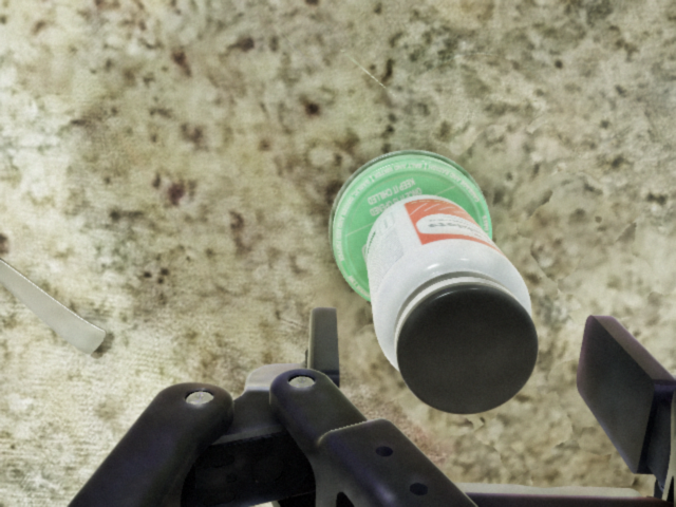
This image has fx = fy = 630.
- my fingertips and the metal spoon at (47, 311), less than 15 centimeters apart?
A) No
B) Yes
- A)
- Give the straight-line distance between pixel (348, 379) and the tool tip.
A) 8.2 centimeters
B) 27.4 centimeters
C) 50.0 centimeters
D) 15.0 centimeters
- D)
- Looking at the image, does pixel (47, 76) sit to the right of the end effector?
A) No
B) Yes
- A)
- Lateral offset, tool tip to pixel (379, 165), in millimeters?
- 14 millimeters to the left.
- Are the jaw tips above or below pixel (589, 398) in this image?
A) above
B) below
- A)
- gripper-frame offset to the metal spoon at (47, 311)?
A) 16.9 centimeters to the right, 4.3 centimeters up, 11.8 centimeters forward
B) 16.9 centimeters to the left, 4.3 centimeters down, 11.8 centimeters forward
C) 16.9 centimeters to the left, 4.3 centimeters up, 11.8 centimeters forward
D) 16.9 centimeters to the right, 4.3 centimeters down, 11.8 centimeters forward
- B)
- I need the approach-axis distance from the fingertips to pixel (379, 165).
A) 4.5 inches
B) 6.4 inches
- A)
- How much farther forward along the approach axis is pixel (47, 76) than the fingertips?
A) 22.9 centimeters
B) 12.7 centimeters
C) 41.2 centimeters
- B)
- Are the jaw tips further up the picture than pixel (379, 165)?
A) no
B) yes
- A)
